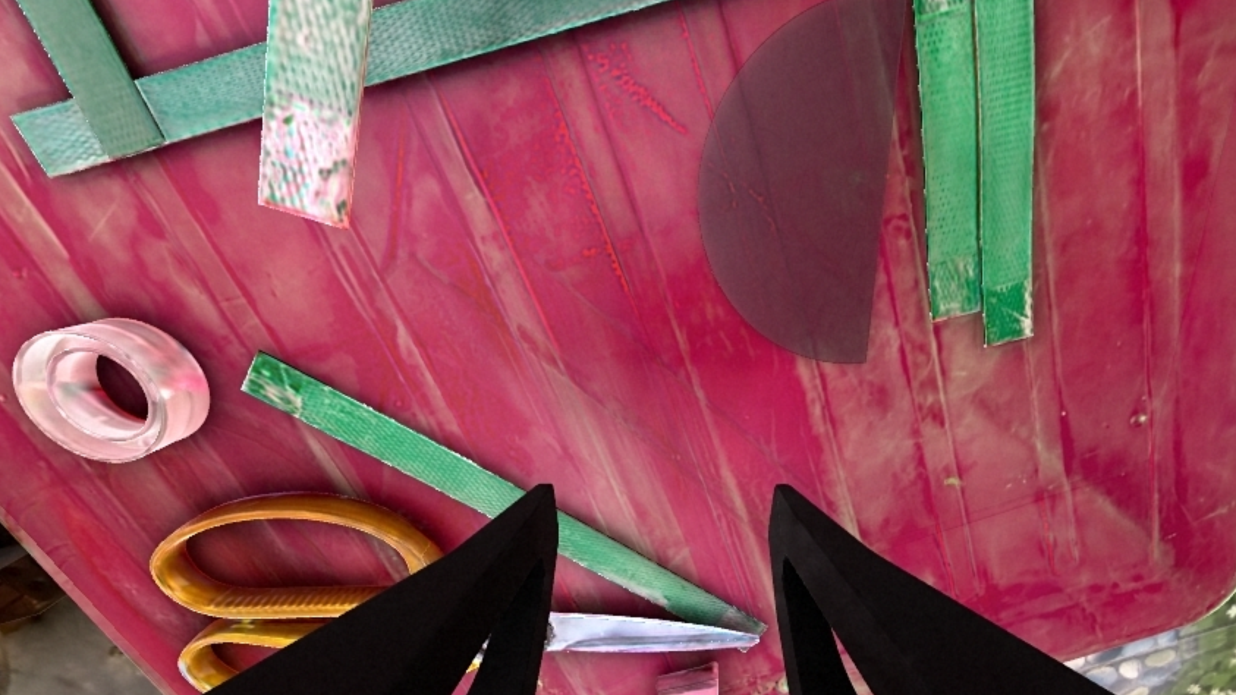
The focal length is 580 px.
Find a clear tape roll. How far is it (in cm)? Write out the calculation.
Pixel: (66, 408)
Endpoints: (96, 321), (128, 461)
Size in the image = √((128 - 96)² + (461 - 321)²) = 144 px
Actual size ≈ 4.1 cm
Distance from the camera = focal length · actual size / size in the image = 580 · 4.1 / 144 = 16.5 cm
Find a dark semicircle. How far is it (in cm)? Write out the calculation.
Pixel: (793, 216)
Endpoints: (700, 156), (886, 177)
Size in the image = √((886 - 700)² + (177 - 156)²) = 187 px
Actual size ≈ 5.4 cm
Distance from the camera = focal length · actual size / size in the image = 580 · 5.4 / 187 = 16.7 cm
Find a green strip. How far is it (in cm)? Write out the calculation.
Pixel: (314, 104)
Endpoints: (266, 37), (367, 47)
Size in the image = √((367 - 266)² + (47 - 37)²) = 101 px
Actual size ≈ 1.6 cm
Distance from the camera = focal length · actual size / size in the image = 580 · 1.6 / 101 = 9.2 cm
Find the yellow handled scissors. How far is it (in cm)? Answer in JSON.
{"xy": [169, 563], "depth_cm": 19.3}
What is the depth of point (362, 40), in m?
0.093
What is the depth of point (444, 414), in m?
0.188
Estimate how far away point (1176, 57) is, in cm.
15.9
